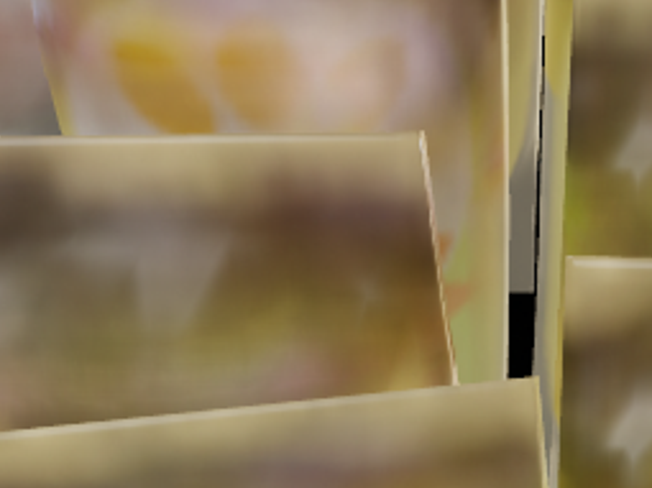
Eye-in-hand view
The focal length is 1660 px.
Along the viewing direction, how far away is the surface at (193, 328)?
0.12 metres.
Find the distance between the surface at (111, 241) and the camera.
0.12 metres.
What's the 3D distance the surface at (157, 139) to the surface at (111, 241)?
0.01 metres.
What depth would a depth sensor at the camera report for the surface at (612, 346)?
0.12 metres.
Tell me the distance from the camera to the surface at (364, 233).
0.12 metres.
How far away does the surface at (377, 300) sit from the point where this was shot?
0.12 metres.
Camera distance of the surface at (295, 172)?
0.11 metres.
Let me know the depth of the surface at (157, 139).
0.11 metres.
